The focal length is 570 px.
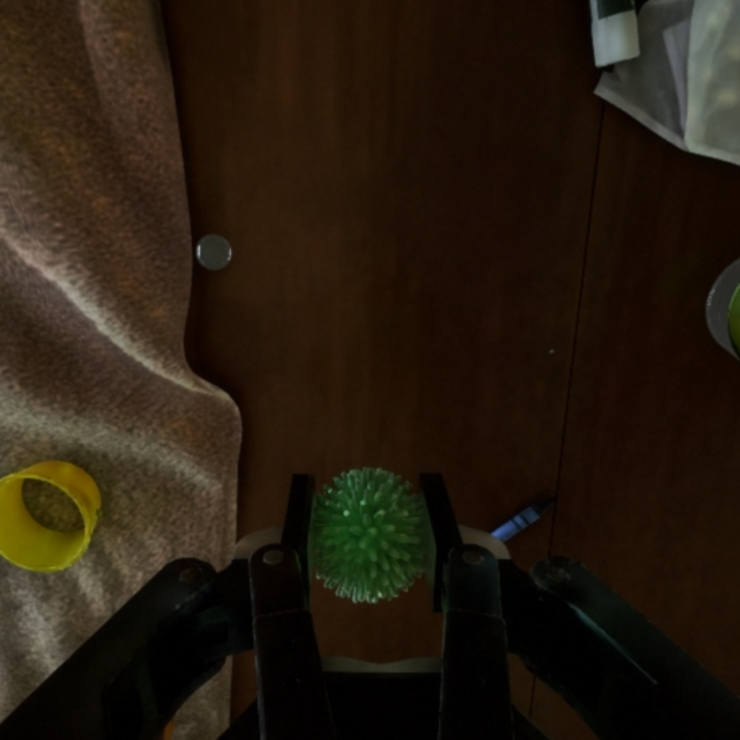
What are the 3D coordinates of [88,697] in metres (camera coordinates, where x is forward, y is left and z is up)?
(0.100, 0.050, -0.058)

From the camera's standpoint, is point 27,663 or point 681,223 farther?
point 27,663

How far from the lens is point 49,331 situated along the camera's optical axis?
29.2cm

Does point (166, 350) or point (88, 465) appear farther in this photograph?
point (88, 465)

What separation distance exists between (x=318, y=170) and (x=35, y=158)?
129mm

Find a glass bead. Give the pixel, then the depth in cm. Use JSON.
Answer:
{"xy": [209, 250], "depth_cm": 29.2}

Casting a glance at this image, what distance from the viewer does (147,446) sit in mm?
314

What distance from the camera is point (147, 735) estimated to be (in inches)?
4.61

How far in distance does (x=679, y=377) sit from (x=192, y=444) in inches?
10.68

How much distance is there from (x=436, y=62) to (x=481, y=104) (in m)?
0.029

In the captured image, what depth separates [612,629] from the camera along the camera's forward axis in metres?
0.119

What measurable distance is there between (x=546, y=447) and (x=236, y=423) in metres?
0.177

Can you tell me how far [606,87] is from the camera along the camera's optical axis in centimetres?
27.4

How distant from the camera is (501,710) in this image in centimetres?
9.6

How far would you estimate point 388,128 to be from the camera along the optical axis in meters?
0.285

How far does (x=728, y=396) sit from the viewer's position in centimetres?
32.7

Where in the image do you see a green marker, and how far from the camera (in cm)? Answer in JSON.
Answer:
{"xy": [611, 47], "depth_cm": 26.1}

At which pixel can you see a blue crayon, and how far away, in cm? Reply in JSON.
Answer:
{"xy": [507, 531], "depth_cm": 34.2}

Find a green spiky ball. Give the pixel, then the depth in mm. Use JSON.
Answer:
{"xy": [376, 542], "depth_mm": 161}

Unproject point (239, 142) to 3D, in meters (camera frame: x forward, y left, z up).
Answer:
(0.286, 0.066, 0.114)

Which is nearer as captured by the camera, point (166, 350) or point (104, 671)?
point (104, 671)
